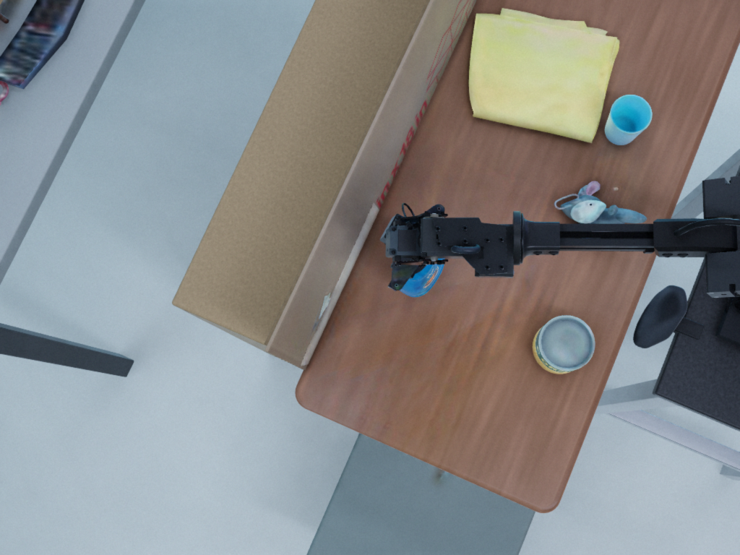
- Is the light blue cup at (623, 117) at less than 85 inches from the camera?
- yes
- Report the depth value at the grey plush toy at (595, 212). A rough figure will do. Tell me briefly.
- The camera is 41 inches from the grey plush toy at (595, 212).
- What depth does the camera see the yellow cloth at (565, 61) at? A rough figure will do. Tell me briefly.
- Somewhere near 44 inches.
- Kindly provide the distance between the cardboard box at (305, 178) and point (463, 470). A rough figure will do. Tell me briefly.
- 17 inches
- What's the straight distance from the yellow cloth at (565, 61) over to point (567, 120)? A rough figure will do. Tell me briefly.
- Somewhere around 3 inches.
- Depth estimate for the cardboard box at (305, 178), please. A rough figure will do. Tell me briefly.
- I'd estimate 45 inches.
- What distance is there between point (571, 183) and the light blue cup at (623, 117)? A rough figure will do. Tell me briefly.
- I get 4 inches.
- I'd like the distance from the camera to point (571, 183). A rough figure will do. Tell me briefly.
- It's 43 inches away.
